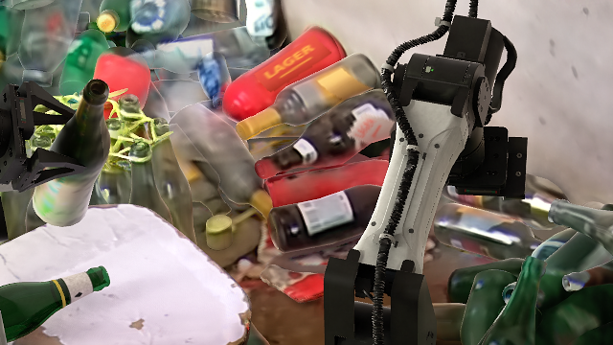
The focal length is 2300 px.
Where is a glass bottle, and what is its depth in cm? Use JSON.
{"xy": [62, 192], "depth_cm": 274.9}
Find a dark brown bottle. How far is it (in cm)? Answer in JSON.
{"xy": [339, 220], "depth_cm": 321.3}
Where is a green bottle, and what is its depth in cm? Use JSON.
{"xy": [30, 302], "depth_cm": 271.2}
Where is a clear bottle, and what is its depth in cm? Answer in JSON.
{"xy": [298, 99], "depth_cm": 330.8}
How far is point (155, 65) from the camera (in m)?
3.43
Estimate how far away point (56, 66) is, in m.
3.51
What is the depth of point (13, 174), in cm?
265.1
